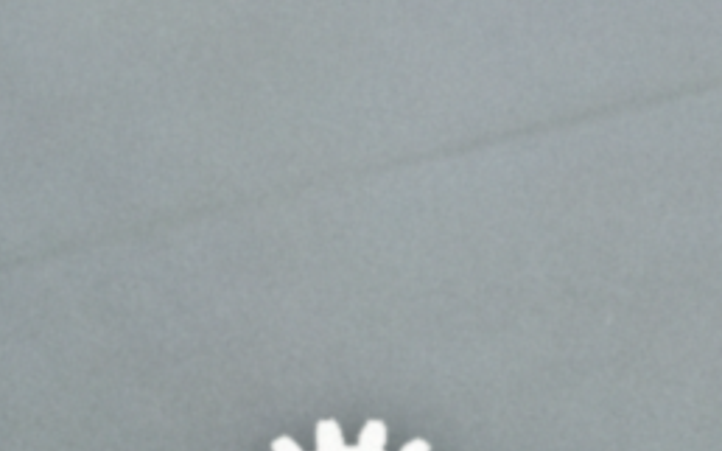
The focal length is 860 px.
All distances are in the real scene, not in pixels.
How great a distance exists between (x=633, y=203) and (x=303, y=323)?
0.079 meters

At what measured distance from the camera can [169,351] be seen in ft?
0.579

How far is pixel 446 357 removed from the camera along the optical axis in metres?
0.176

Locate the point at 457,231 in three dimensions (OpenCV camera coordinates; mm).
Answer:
(21, 2, 191)

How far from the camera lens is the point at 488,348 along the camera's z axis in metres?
0.177

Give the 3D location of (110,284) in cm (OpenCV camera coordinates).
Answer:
(-5.3, 1.3, 18.4)

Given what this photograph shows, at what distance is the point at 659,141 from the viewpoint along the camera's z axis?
8.00 inches

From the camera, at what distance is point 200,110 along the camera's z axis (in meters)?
0.207

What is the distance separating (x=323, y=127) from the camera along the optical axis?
20.5 cm

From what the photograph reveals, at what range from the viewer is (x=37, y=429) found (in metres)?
0.168

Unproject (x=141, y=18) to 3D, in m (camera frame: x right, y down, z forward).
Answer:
(-0.054, -0.049, 0.221)

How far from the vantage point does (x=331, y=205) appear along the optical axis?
19.4cm

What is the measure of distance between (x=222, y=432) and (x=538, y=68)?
11.5cm

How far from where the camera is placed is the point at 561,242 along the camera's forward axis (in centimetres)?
19.0
